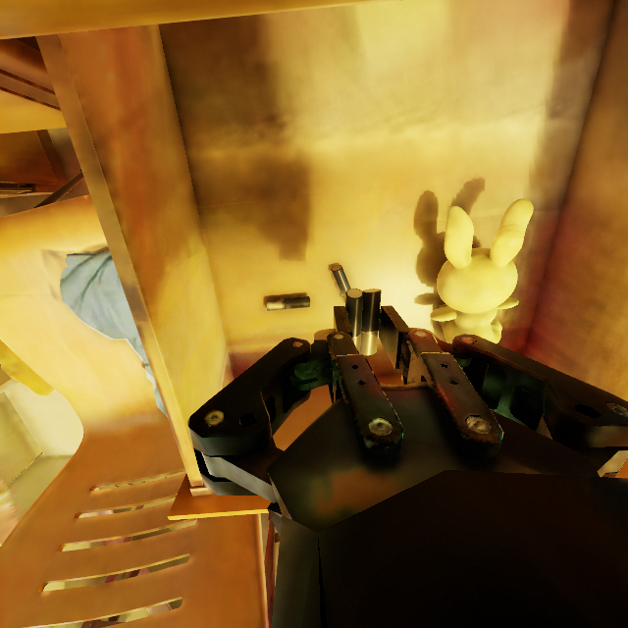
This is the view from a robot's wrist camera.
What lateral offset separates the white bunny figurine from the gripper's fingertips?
10.4cm to the right
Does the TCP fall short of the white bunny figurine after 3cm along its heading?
Yes
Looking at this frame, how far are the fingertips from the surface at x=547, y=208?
21.2cm
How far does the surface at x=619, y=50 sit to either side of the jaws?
18.2cm to the right
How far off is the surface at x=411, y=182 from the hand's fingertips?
13.9cm
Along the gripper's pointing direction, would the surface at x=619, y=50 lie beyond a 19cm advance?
No
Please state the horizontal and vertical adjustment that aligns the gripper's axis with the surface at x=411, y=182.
5.3cm to the right, 8.0cm up
